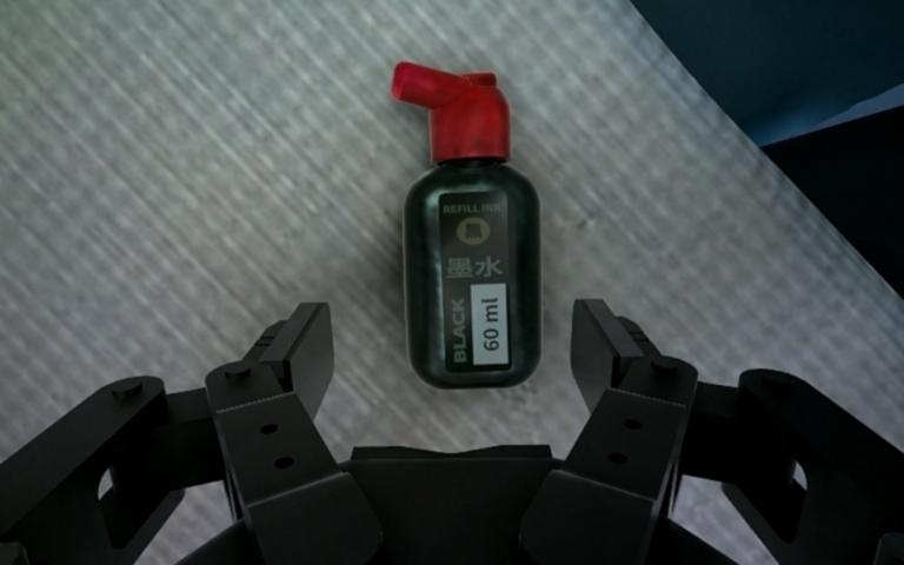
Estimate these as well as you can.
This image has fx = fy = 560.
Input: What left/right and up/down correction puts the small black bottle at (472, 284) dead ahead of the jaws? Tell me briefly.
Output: About 0.3 inches to the right and 0.1 inches up.
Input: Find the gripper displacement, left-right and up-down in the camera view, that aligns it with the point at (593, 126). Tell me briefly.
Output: Correction is 2.1 inches to the right and 2.0 inches up.
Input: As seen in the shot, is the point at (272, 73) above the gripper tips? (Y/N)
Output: Y.
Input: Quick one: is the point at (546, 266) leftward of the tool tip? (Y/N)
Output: N
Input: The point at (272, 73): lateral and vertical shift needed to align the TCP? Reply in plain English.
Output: 2.6 inches to the left and 2.7 inches up in the gripper's frame.
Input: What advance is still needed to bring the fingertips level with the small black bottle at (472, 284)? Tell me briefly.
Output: 1.4 inches.
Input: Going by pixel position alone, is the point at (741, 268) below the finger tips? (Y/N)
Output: N.
